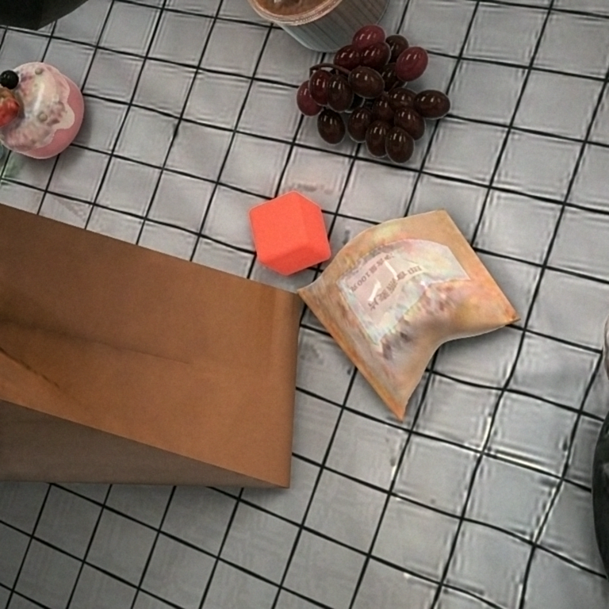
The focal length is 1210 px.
- Report the depth value at the pink cake seen at 36,101. Tell me briefly.
- The pink cake seen at 36,101 sits about 85.9 centimeters away.
- Which one is less deep in the scene, the spot at pixel 10,7 or the coral-red cube seen at 284,224? Tell me briefly.
- The spot at pixel 10,7 is closer.
- distance from camera to the dark red grapes seen at 384,69? Tell me briefly.
- 74.9 centimeters.
